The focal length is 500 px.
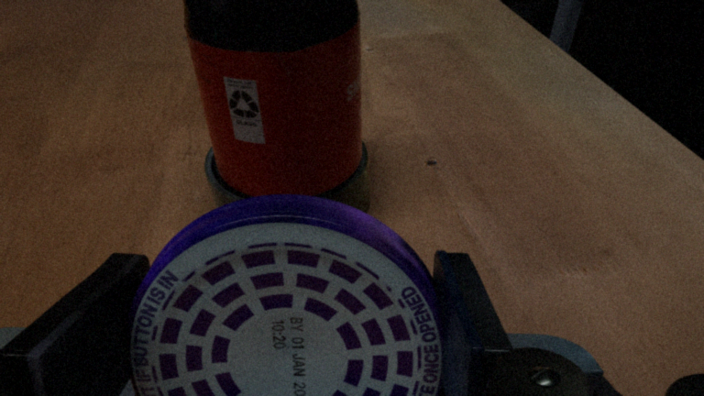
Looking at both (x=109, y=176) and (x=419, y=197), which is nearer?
(x=419, y=197)

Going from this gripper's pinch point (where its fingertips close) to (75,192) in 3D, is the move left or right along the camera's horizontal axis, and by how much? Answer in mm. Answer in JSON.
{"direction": "left", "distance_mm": 138}

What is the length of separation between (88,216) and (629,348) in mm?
255

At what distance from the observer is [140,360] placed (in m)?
0.099

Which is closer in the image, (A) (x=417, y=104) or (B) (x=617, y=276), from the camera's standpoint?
(B) (x=617, y=276)

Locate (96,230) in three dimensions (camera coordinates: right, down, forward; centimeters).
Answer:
(-12.7, 1.6, 24.8)

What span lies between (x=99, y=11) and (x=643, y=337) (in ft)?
1.720

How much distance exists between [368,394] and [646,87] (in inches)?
27.73

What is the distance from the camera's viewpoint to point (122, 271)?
0.098 metres

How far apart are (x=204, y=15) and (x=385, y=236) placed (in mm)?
123

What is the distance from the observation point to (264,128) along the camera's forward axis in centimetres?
19.7

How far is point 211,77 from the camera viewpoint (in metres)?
0.192

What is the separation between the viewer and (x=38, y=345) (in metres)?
0.075

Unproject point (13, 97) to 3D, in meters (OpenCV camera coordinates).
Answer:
(-0.243, -0.072, 0.357)

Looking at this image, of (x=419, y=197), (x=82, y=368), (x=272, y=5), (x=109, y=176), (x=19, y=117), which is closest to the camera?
(x=82, y=368)

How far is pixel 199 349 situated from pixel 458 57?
0.342 m

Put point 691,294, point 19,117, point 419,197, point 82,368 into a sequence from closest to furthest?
point 82,368
point 691,294
point 419,197
point 19,117

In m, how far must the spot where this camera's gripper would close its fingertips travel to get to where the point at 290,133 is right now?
0.095

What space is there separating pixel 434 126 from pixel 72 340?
0.261m

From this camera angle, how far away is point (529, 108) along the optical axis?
327mm

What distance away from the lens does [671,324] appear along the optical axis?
198mm

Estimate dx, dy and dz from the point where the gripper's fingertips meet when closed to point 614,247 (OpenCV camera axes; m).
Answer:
(0.135, 0.004, 0.113)

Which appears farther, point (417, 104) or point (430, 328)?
point (417, 104)

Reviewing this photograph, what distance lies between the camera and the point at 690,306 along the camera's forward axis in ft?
0.669

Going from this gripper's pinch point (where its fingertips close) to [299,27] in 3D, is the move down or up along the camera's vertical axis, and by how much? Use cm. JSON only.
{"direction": "up", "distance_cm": 7.9}

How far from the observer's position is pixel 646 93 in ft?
2.177

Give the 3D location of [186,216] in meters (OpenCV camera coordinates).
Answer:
(-0.084, 0.010, 0.254)
